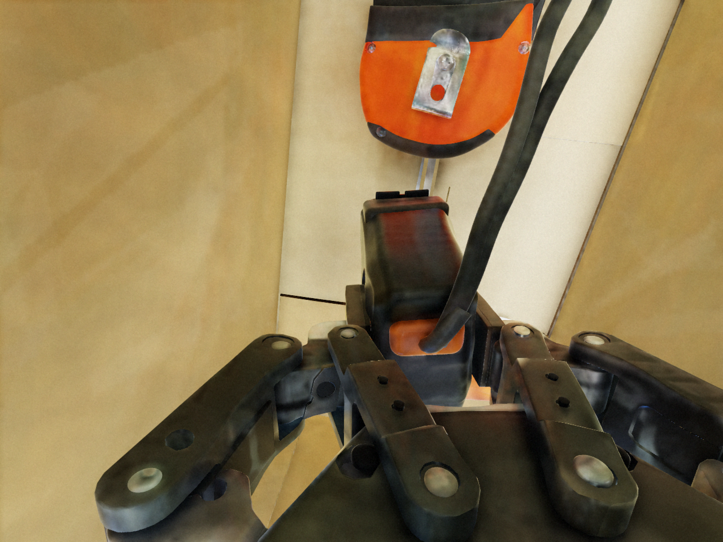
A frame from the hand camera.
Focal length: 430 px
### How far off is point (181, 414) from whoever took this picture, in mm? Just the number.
87

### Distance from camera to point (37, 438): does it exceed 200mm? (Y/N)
N

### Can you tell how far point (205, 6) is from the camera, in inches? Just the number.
5.7

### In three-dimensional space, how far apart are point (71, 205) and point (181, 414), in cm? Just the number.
5.7

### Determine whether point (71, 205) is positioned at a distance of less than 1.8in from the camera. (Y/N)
N

